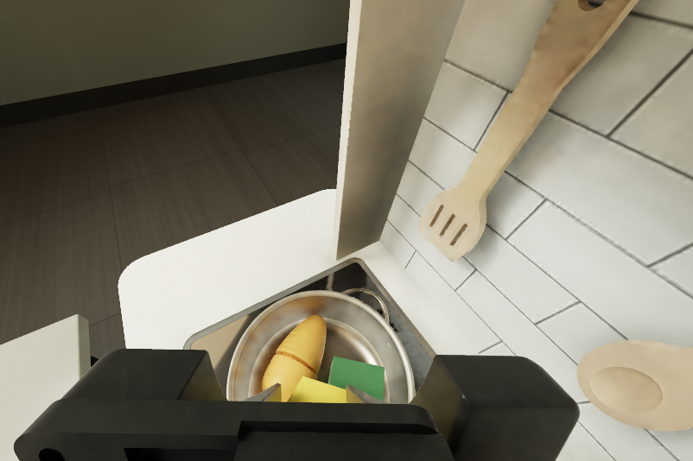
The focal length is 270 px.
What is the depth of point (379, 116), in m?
0.174
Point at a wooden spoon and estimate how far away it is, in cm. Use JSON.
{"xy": [671, 388], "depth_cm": 11.1}
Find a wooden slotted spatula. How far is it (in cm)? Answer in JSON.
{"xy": [553, 47], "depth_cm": 10.3}
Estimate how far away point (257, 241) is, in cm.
31.2
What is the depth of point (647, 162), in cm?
10.9
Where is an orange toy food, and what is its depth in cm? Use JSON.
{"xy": [309, 351], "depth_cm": 20.1}
